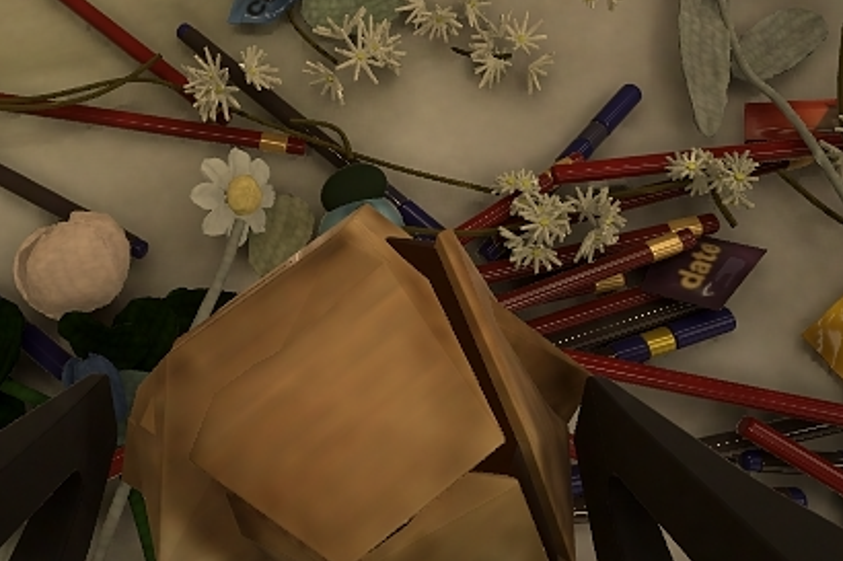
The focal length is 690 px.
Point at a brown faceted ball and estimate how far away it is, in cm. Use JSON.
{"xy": [373, 481], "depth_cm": 8.3}
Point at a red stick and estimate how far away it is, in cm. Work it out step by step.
Pixel: (574, 173)
Edges: (551, 175), (670, 162)
Size in the image = √((670 - 551)² + (175 - 162)²) = 120 px
True size ≈ 4.5 cm
Depth = focal length × true size / size in the image = 690 × 4.5 / 120 = 25.9 cm
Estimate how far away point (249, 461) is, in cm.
8.5
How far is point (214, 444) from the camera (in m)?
0.09
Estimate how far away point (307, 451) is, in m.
0.09
